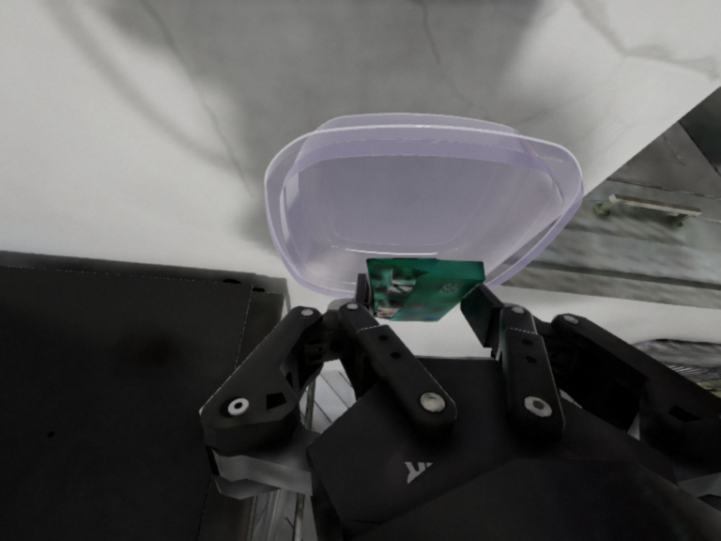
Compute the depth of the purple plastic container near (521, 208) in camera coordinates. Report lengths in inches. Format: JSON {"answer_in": 7.4}
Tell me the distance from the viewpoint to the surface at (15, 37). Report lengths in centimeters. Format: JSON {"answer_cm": 12.8}
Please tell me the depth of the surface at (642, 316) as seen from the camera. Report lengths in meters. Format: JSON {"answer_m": 0.406}
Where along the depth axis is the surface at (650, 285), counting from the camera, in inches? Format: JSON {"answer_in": 14.7}
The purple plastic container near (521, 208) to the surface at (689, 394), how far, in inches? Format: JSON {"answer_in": 5.2}
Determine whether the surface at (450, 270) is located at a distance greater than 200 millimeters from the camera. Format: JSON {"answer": false}
